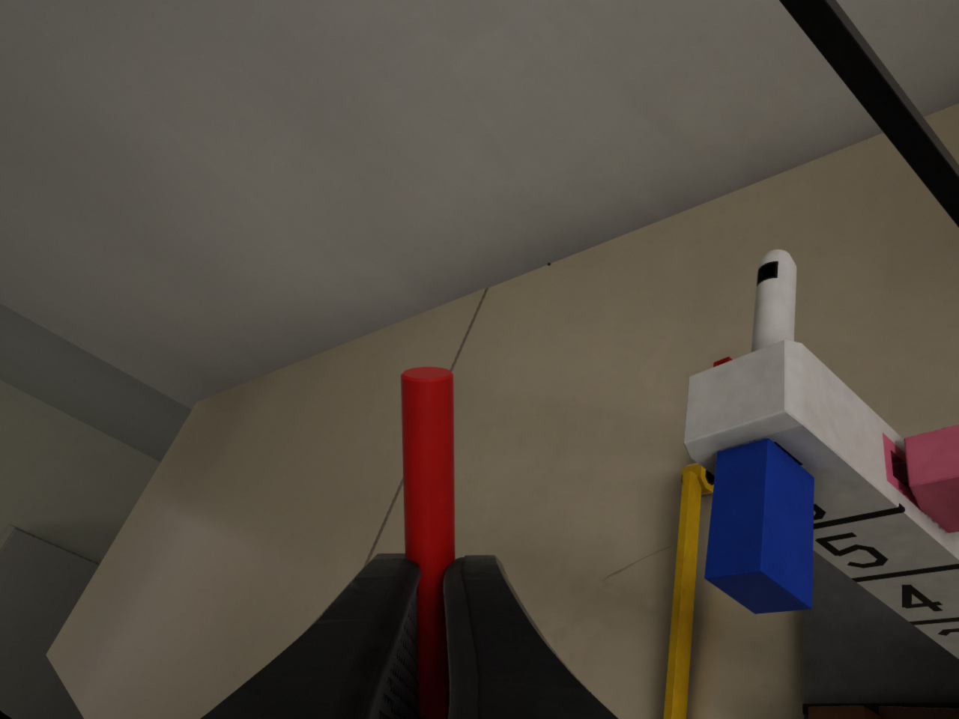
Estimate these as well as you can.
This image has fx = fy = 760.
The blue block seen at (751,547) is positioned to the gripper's right.
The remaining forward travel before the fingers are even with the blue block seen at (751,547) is thirty-two millimetres.
